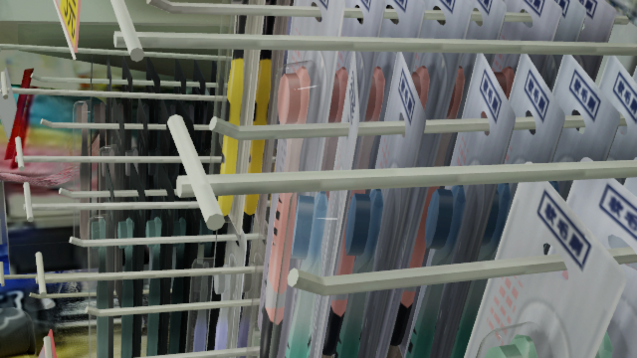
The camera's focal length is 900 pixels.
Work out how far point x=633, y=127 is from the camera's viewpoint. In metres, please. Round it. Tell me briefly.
I'd estimate 0.35 meters.
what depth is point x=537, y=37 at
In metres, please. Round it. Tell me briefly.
Around 0.43 meters.
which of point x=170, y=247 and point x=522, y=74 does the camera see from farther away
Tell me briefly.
Point x=170, y=247 sits farther back.
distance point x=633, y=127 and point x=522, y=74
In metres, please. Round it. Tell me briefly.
I get 0.05 meters.
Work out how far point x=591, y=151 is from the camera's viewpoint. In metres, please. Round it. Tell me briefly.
Depth: 0.34 meters.
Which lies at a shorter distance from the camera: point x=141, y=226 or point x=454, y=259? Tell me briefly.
Point x=454, y=259, it seems.
